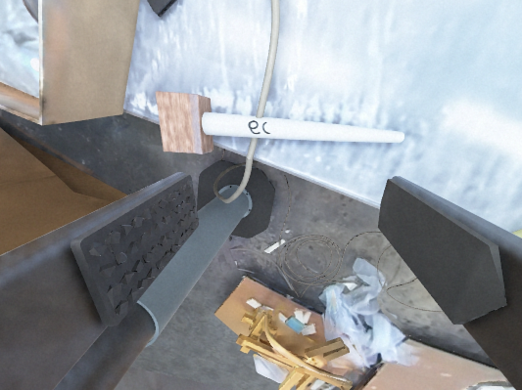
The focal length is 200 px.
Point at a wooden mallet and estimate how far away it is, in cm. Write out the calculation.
Pixel: (182, 131)
Endpoints: (159, 121), (403, 139)
Apparent size = sqrt((403 - 159)**2 + (139 - 121)**2) = 245 px
Actual size ~ 38.4 cm
Depth = focal length * actual size / apparent size = 200 * 38.4 / 245 = 31.3 cm
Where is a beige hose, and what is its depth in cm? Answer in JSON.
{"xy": [264, 91], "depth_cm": 30.6}
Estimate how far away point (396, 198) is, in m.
0.081
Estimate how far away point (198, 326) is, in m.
1.606
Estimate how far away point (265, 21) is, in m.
0.308
